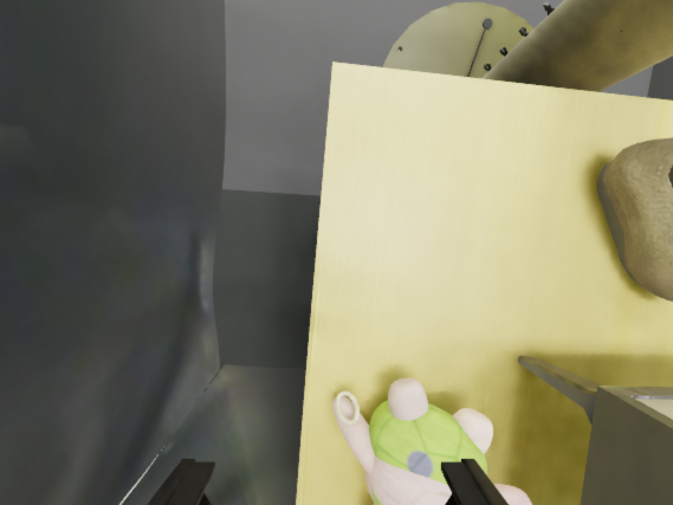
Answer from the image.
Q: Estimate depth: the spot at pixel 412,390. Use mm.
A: 327mm
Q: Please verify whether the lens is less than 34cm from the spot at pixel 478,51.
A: no
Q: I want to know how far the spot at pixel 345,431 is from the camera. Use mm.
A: 354mm
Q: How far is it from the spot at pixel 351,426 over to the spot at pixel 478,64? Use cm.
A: 97.3cm
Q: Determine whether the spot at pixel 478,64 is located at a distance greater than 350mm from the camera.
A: yes
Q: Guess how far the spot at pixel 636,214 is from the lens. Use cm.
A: 32.8cm
